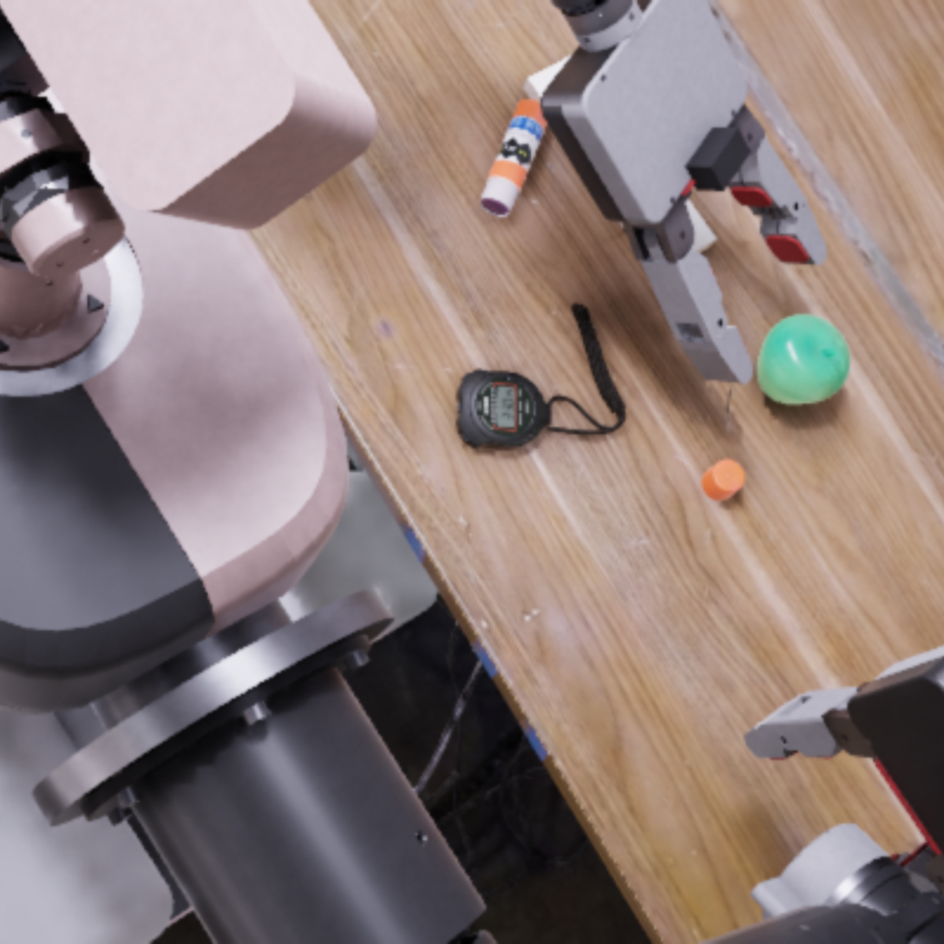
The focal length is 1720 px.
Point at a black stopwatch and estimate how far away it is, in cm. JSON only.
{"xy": [522, 414], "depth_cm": 128.2}
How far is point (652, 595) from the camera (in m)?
1.298
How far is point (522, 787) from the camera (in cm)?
210.9
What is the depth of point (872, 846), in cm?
93.5
